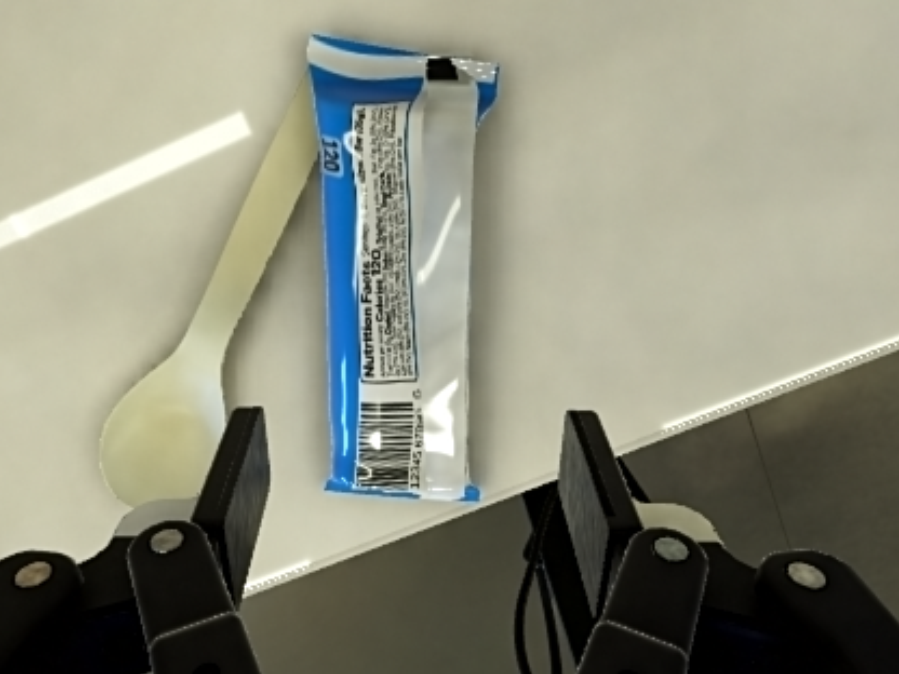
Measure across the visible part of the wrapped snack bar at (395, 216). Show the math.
Actual size: about 12.6 cm
Edge pixels: (383, 496), (403, 50)
Size in the image = sqrt((403 - 383)^2 + (496 - 50)^2) = 446 px
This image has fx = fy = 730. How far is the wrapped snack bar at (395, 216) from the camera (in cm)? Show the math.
Depth = focal length * actual size / size in the image = 730 * 12.6 / 446 = 20.6 cm
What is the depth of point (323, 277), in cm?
22.0
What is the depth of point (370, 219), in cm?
19.5
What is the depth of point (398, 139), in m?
0.190
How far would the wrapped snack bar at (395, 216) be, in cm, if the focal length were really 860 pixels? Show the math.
Depth = focal length * actual size / size in the image = 860 * 12.6 / 446 = 24.3 cm
